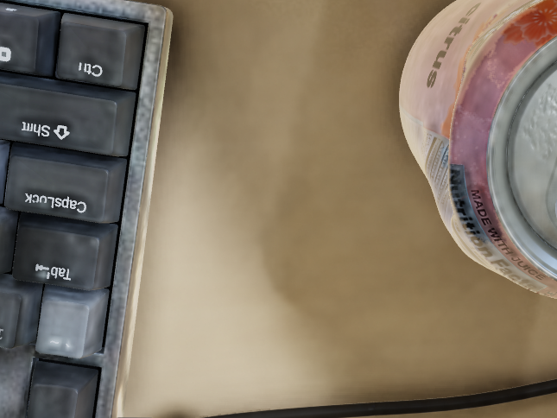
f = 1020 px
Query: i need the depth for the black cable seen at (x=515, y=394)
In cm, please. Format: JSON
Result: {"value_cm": 31.7}
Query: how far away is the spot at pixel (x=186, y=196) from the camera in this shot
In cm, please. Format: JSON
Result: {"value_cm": 31.7}
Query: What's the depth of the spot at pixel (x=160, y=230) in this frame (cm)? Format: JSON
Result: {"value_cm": 32.0}
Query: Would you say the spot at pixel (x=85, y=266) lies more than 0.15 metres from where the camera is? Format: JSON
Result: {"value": true}
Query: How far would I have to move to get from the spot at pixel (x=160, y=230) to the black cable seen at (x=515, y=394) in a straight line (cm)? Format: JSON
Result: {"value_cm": 12.3}
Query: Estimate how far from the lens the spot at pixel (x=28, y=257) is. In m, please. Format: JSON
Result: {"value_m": 0.288}
